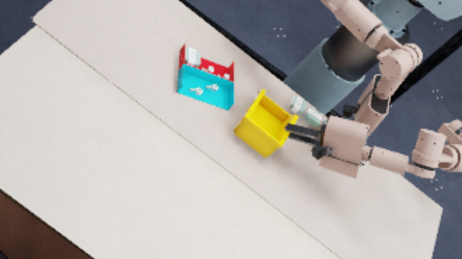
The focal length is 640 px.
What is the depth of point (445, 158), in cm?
148.1
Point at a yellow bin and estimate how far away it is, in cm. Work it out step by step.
Pixel: (269, 115)
Opposite edges: (246, 109), (285, 140)
Apparent span = sqrt((285 - 246)**2 + (140 - 109)**2) = 50 px
Actual span ~ 12.0 cm
Depth = focal length * actual span / apparent span = 640 * 12.0 / 50 = 153.6 cm
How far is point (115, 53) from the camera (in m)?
1.508
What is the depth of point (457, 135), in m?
1.673
